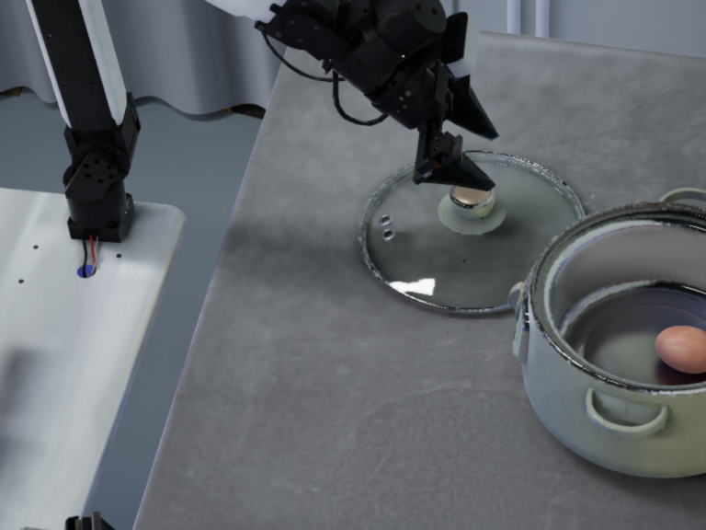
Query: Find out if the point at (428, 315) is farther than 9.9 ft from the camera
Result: no
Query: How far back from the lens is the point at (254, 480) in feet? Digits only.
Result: 5.4
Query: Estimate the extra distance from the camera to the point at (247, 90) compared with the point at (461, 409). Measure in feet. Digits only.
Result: 4.7
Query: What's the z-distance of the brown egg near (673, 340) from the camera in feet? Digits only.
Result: 5.3
